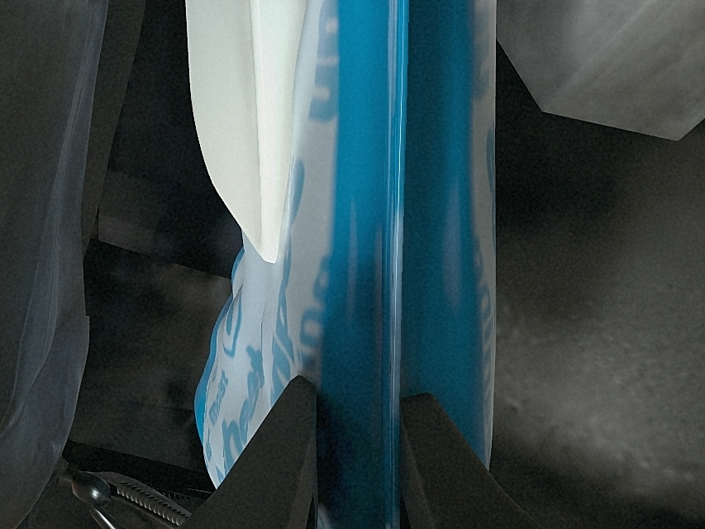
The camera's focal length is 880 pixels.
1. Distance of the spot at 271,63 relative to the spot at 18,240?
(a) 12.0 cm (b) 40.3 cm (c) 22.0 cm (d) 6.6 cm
d
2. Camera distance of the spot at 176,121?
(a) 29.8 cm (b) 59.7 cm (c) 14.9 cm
a
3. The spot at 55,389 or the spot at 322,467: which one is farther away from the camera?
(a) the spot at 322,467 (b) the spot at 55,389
b
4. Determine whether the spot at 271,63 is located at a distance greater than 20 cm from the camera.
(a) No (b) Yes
a
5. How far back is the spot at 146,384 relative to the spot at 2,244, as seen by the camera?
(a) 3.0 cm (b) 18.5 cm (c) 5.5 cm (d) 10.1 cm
b
